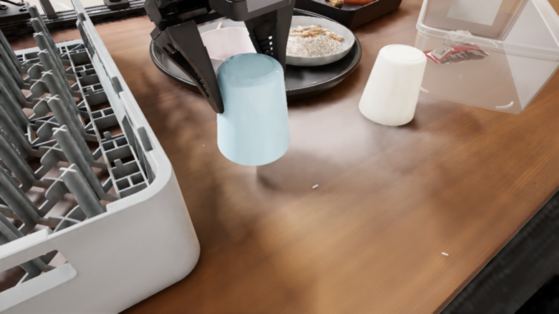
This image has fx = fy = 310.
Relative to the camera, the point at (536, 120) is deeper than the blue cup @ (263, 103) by 17.4 cm.
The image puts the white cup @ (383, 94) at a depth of 39.2 cm.
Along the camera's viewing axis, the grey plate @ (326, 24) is 61.2 cm out.
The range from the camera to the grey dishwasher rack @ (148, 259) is 21.6 cm.
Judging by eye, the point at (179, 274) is 24.7 cm from the camera.
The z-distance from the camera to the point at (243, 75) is 25.4 cm.
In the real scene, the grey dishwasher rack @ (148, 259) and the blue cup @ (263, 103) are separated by 14.6 cm, point to point.
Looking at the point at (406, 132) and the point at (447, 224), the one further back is the point at (406, 132).
